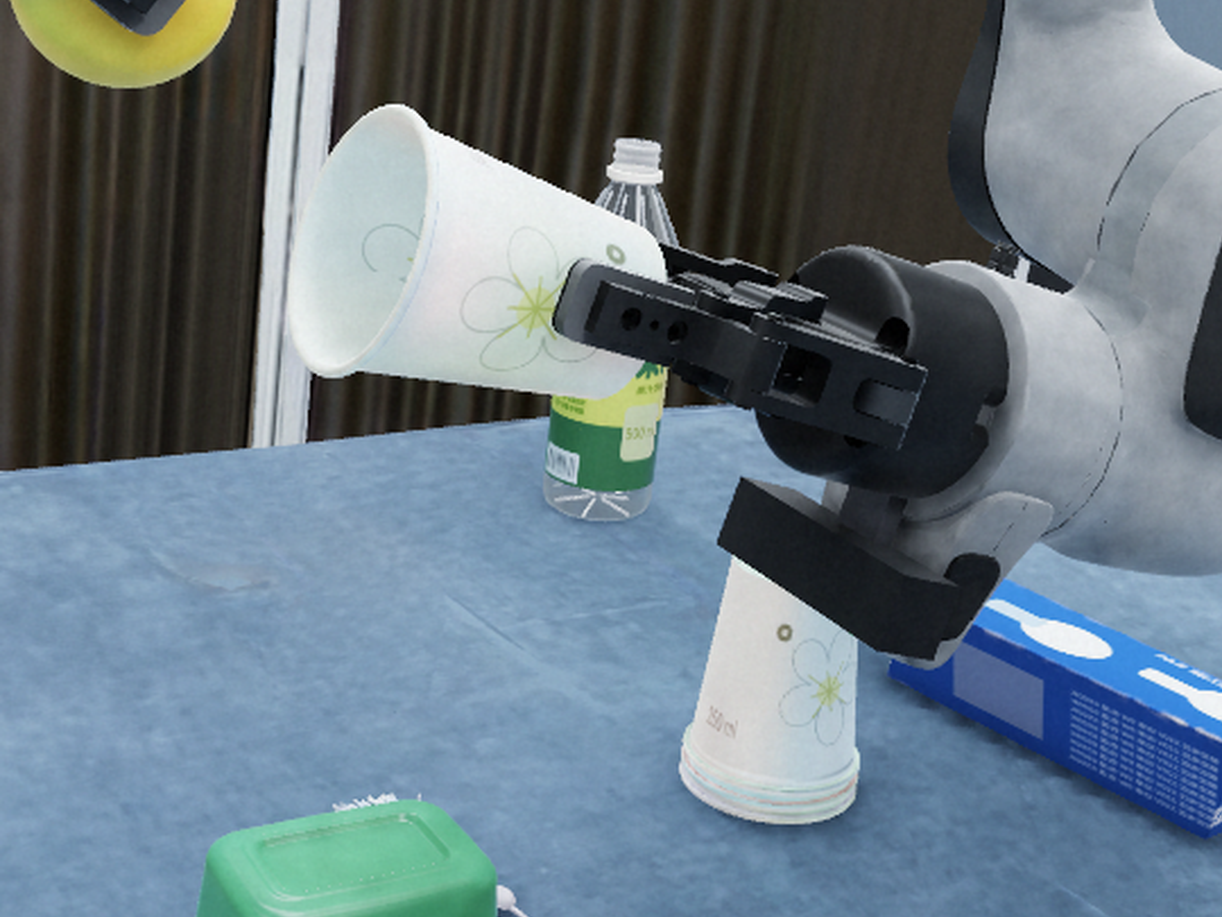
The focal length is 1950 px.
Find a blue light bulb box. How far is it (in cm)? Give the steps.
Pixel: (999, 671)
Opposite edges: (1064, 767), (1129, 636)
Size in the image = sqrt((1129 - 1064)**2 + (767 - 636)**2) = 146 px
Physical size ~ 6.8 cm
Distance = focal length * physical size / size in the image = 1950 * 6.8 / 146 = 90.8 cm
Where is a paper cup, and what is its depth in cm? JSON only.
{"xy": [784, 818], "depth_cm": 78.4}
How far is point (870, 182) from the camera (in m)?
1.592
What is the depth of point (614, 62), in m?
1.516
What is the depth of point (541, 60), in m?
1.502
